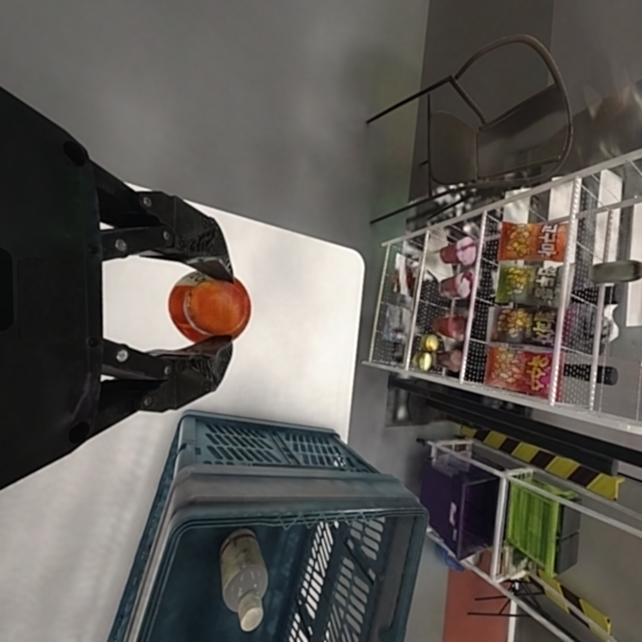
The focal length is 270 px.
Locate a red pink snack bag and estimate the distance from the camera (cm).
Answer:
(536,372), 94.1 cm

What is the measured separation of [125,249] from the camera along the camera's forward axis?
9.4cm

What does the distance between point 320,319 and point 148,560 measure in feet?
1.325

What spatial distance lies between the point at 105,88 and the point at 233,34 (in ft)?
2.078

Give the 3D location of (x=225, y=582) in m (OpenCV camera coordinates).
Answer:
(-0.141, 0.385, 0.393)

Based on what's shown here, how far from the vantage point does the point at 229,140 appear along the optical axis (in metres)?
1.206

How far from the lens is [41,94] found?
0.929 m

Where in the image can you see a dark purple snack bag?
(540, 323)

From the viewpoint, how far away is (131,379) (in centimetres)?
12.0

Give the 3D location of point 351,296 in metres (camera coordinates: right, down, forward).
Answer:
(0.065, -0.052, 0.574)

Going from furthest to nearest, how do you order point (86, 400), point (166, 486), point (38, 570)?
point (38, 570) → point (166, 486) → point (86, 400)

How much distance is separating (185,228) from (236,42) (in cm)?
167.7

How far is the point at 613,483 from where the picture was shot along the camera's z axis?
1225 millimetres

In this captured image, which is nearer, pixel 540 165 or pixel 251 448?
pixel 251 448

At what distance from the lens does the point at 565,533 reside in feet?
3.903

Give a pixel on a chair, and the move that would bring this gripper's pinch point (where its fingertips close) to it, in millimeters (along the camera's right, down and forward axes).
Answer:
[547, 120], offset (1120, -921, 1033)

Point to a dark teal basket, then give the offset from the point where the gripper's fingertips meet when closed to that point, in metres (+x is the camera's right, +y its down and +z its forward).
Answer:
(176,563), offset (-0.166, 0.405, 0.232)

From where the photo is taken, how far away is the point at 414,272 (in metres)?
1.544

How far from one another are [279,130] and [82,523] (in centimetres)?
154.8

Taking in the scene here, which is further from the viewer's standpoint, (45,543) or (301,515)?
(45,543)

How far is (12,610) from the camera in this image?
357 millimetres
